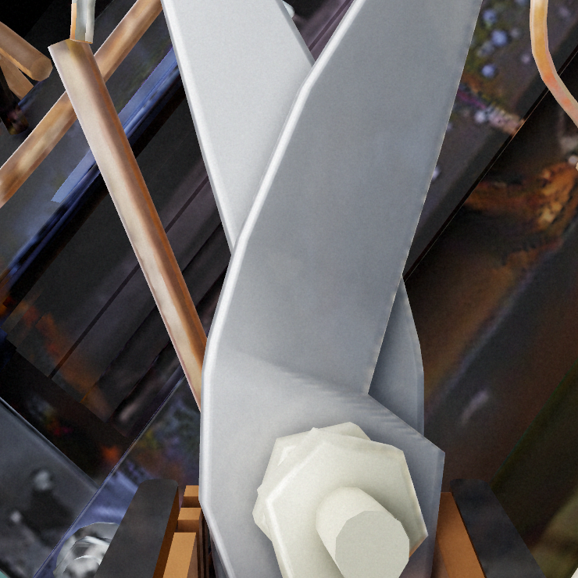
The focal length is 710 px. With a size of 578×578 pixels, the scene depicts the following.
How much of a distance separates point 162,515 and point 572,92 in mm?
272

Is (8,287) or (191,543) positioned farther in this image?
(8,287)

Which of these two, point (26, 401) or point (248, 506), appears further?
point (26, 401)

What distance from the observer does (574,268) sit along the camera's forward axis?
10.88 inches

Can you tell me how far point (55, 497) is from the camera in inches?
9.19

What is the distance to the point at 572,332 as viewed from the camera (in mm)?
272

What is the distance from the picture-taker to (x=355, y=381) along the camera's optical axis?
0.069 meters

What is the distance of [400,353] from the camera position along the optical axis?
75mm

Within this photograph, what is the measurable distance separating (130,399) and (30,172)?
8.1 centimetres

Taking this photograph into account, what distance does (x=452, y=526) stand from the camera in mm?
68

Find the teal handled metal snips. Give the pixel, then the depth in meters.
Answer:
(334, 169), 0.070 meters

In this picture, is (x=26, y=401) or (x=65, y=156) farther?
(x=26, y=401)

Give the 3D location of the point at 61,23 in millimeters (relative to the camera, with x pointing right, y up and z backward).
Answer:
(-99, 116, -310)

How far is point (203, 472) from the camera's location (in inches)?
2.55

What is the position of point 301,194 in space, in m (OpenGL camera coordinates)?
(0.001, 0.009, -0.068)

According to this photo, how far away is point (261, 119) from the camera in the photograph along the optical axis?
0.075 metres

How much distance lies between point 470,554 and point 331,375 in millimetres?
20

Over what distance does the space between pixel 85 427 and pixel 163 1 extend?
0.762 feet
